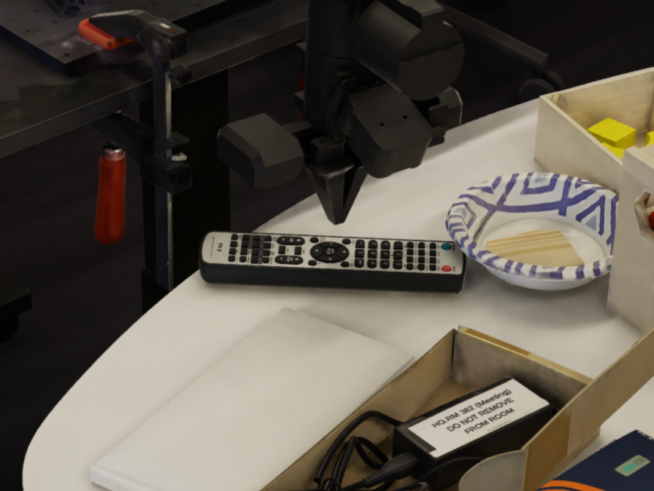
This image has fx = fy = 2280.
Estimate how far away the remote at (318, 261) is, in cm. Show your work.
True span ≈ 20.4 cm
Endpoints: (199, 256), (465, 268)
Span in pixels = √((465 - 199)² + (268 - 256)²) = 266 px
Distance = focal length × true span / span in pixels = 2280 × 20.4 / 266 = 174.9 cm
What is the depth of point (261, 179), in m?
1.631
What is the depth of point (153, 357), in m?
1.678
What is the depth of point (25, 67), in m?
1.751
